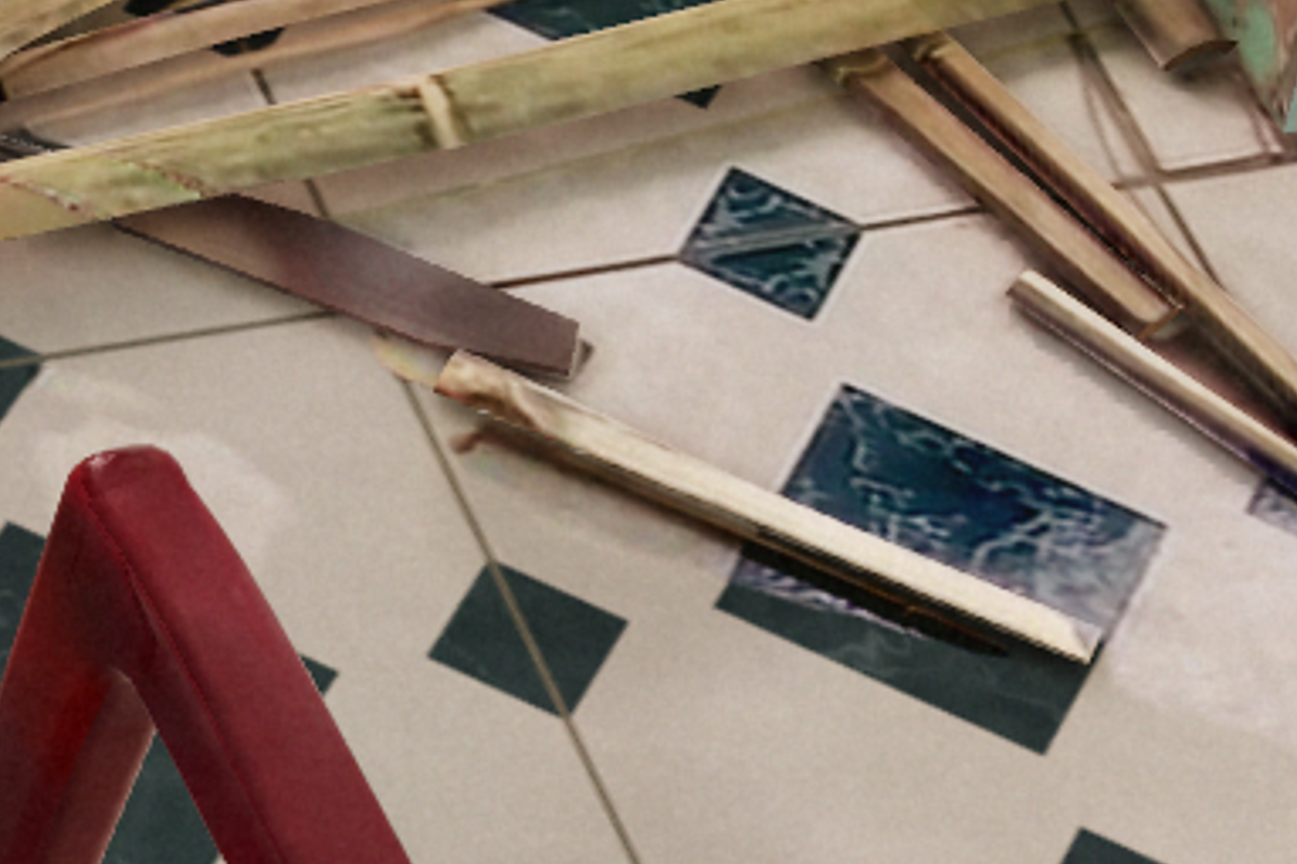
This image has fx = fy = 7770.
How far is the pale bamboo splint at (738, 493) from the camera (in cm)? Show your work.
Actual size ≈ 23.6 cm
Edge pixels: (443, 369), (1096, 644)
Size in the image = √((1096 − 443)² + (644 − 369)²) = 709 px
Distance = focal length × actual size / size in the image = 7770 × 23.6 / 709 = 258.6 cm
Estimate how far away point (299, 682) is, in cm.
189.0
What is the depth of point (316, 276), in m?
2.61
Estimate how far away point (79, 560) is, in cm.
193.2
